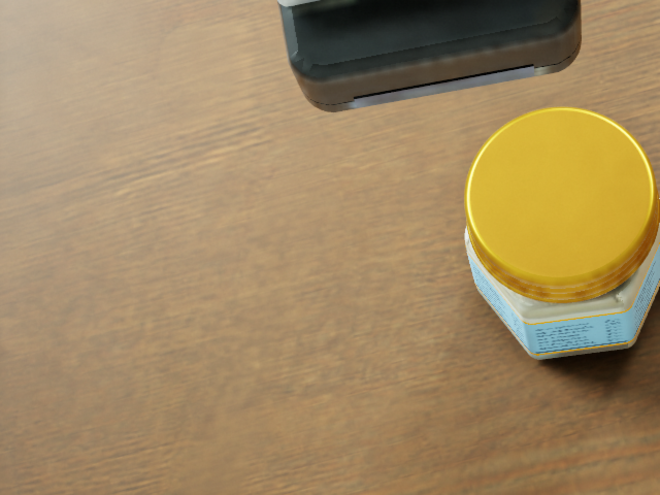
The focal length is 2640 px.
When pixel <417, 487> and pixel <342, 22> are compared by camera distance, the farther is pixel <417, 487>.
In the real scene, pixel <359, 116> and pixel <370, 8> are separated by 24.0cm, point to point.
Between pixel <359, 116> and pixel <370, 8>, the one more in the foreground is pixel <370, 8>.
